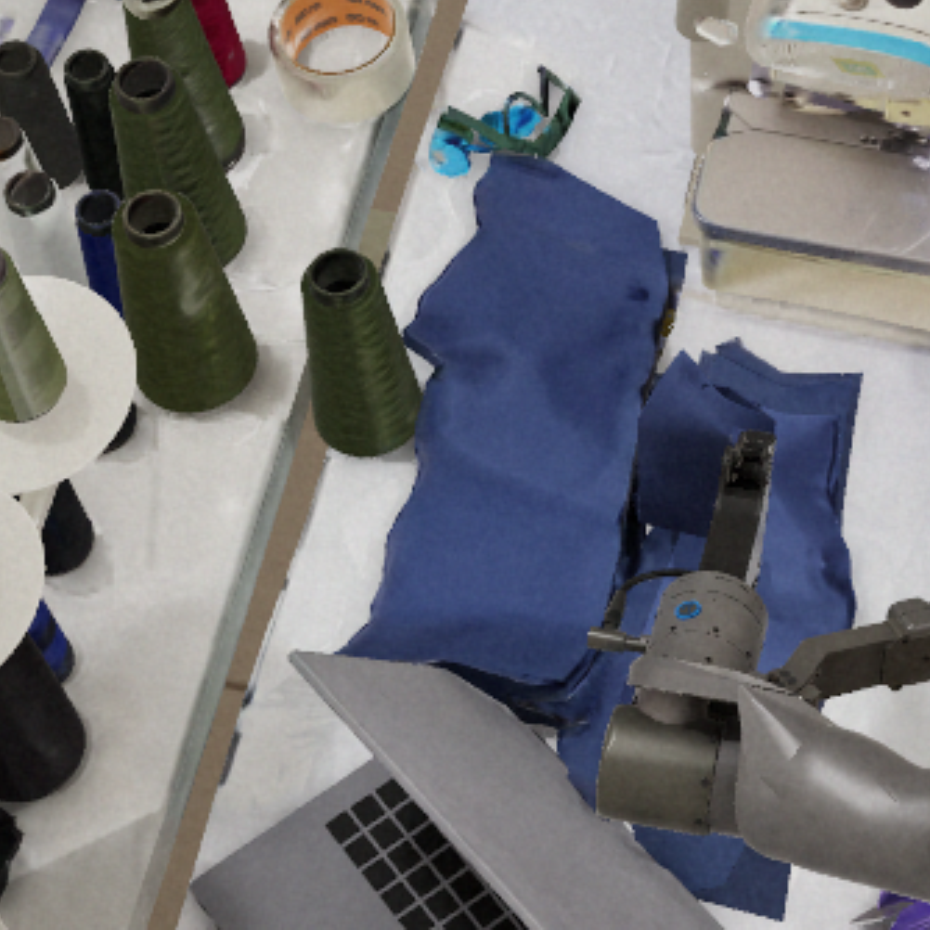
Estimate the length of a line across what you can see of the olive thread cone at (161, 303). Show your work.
Physical size ≈ 6.7 cm
Edges: (122, 311), (232, 289)
Size in the image = √((232 - 122)² + (311 - 289)²) = 112 px
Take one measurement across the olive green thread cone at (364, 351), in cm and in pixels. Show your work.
Physical size ≈ 6.1 cm
Edges: (306, 357), (405, 347)
Size in the image = √((405 - 306)² + (357 - 347)²) = 100 px
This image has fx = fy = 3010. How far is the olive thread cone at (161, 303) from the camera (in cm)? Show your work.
Depth = focal length · physical size / size in the image = 3010 · 6.7 / 112 = 180.1 cm
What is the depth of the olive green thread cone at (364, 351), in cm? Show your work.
Depth = focal length · physical size / size in the image = 3010 · 6.1 / 100 = 183.6 cm
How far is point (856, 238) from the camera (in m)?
1.889
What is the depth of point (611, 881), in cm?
168.1
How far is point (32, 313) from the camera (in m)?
1.530
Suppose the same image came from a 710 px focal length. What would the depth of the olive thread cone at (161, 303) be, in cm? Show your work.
Depth = focal length · physical size / size in the image = 710 · 6.7 / 112 = 42.5 cm
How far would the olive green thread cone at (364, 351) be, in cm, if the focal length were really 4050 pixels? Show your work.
Depth = focal length · physical size / size in the image = 4050 · 6.1 / 100 = 247.1 cm
